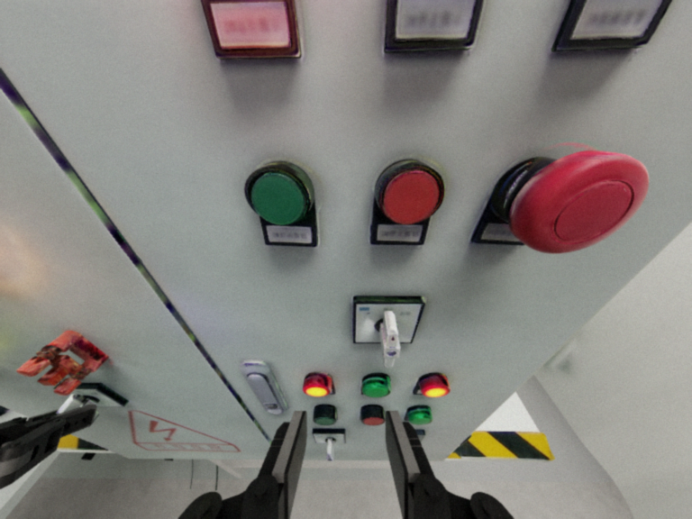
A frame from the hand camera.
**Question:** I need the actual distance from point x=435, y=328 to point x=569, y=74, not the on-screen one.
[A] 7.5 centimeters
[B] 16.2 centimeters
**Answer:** B

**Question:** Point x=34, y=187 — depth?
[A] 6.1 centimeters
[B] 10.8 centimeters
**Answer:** B

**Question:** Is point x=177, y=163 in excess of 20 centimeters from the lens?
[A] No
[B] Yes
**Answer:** A

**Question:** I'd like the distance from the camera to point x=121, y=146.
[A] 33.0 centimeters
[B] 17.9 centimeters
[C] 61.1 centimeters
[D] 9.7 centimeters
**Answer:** D

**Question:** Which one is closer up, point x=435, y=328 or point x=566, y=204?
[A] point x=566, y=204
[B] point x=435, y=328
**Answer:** A

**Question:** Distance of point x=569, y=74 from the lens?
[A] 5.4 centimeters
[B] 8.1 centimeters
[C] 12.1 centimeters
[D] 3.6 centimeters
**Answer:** B

